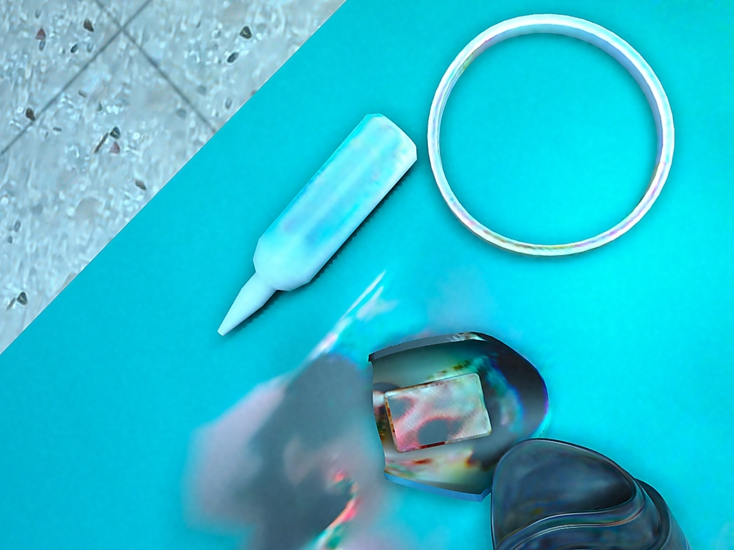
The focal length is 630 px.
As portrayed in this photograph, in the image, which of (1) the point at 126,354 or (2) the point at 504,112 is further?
(1) the point at 126,354

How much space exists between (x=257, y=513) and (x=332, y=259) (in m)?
0.100

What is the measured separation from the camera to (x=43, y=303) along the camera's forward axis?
1087 mm

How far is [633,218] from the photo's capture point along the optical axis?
0.212 m

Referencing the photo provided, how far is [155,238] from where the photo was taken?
255 mm

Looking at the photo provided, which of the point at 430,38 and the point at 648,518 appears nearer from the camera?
the point at 648,518

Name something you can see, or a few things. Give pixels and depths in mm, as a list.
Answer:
- white glue bottle (309, 214): 217 mm
- tape ring (640, 73): 216 mm

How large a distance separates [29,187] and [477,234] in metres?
1.102

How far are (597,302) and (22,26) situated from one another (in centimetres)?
125.3

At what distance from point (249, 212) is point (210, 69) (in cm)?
90.2

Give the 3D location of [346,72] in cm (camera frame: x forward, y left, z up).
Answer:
(24.5, 0.8, 7.9)

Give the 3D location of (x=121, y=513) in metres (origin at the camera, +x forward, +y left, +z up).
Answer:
(0.248, 0.096, -0.094)

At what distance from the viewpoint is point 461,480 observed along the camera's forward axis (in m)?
0.215

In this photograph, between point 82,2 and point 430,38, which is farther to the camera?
point 82,2

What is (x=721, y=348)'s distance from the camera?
210 millimetres

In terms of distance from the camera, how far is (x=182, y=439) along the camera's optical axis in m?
0.245

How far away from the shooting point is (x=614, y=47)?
219 mm

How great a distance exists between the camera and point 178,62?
1075mm
